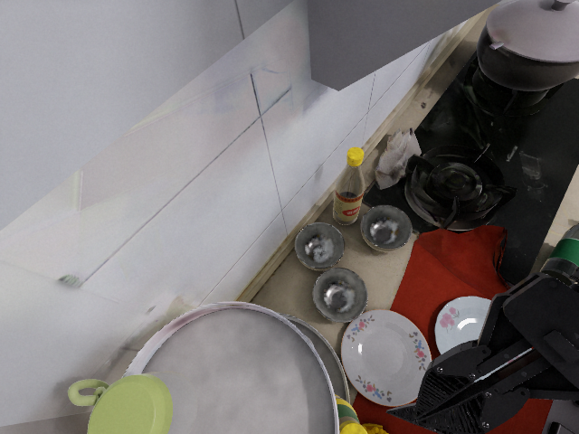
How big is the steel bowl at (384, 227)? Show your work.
Real size ≈ 11.1 cm
Edges: (361, 228), (412, 228)
Size in the image = 412 - 361 = 51 px
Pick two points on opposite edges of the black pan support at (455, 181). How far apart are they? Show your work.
Real size ≈ 20.6 cm
Edges: (416, 197), (497, 165)
Size in the image = √((497 - 416)² + (197 - 165)²) = 87 px
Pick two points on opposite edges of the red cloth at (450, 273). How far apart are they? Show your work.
Real size ≈ 28.5 cm
Edges: (405, 317), (500, 227)
Size in the image = √((500 - 405)² + (317 - 227)²) = 131 px
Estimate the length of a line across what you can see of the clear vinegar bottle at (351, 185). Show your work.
Real size ≈ 5.8 cm
Edges: (335, 184), (364, 187)
Size in the image = √((364 - 335)² + (187 - 184)²) = 29 px
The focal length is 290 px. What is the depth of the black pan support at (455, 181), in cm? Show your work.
Distance = focal length × real size / size in the image = 290 × 20.6 / 87 = 68.7 cm
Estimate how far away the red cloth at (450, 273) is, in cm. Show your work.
Distance = focal length × real size / size in the image = 290 × 28.5 / 131 = 63.1 cm
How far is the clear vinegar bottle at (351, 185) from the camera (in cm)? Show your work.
Distance = focal length × real size / size in the image = 290 × 5.8 / 29 = 58.0 cm
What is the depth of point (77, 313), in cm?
29.6
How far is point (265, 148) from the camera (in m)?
0.41
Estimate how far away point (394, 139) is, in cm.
77.7
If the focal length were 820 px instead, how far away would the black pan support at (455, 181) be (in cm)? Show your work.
Distance = focal length × real size / size in the image = 820 × 20.6 / 87 = 194.2 cm
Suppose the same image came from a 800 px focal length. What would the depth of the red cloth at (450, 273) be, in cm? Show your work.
Distance = focal length × real size / size in the image = 800 × 28.5 / 131 = 174.0 cm
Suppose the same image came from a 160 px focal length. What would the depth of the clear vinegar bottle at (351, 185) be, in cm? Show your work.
Distance = focal length × real size / size in the image = 160 × 5.8 / 29 = 32.0 cm
